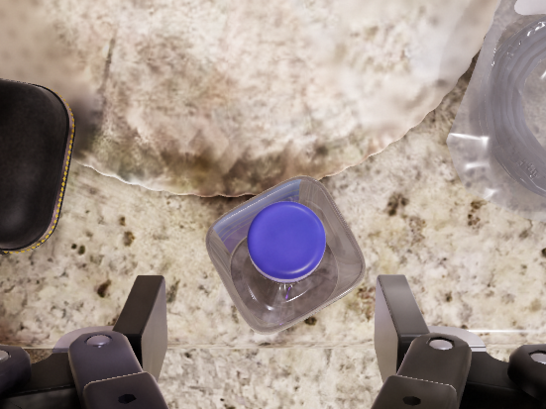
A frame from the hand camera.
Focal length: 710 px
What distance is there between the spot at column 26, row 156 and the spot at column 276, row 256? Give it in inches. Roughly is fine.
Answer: 8 inches
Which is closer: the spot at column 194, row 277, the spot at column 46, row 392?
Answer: the spot at column 46, row 392
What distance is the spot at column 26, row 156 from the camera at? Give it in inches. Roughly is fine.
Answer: 16 inches
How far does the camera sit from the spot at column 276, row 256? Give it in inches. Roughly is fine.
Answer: 10 inches
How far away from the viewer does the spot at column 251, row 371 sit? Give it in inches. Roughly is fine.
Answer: 22 inches
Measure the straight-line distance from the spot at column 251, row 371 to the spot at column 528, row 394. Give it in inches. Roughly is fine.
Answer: 17 inches
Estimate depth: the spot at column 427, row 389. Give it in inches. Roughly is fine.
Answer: 5 inches
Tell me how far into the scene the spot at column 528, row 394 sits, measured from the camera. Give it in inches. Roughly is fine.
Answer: 5 inches
